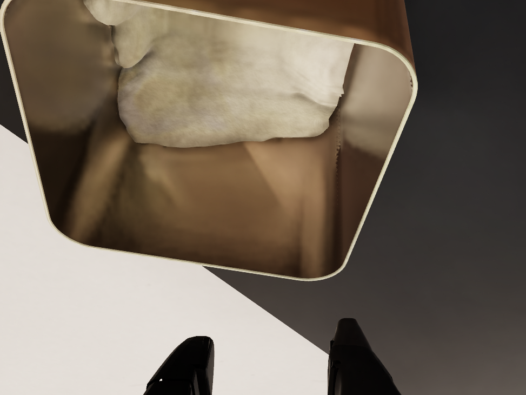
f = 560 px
> Compute the distance along the gripper's forward axis from the finger tips to the spot at pixel [221, 326].
A. 31 centimetres
B. 46 centimetres
C. 15 centimetres
D. 21 centimetres
C
> how far forward must the claw go to be level with the spot at pixel [503, 137]
A. 11 centimetres
B. 8 centimetres
A
> Ignoring left-right and up-down, how far ahead of the fingers along the tool axis is the spot at pixel [14, 342]?
A. 8 centimetres
B. 3 centimetres
C. 16 centimetres
D. 35 centimetres
C
> Sideways, where's the spot at pixel [221, 326] compared to the fingertips?
A. 3 centimetres to the left
B. 3 centimetres to the right
A
